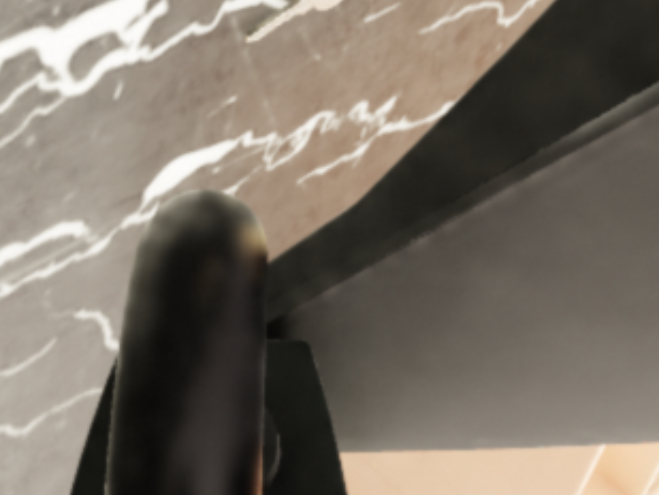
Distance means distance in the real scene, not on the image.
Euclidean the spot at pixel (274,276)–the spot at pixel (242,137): 218mm
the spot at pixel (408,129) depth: 397mm
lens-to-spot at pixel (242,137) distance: 338mm
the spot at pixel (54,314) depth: 329mm
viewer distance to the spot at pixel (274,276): 123mm
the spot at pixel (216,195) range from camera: 81mm
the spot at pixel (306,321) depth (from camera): 121mm
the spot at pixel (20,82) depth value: 270mm
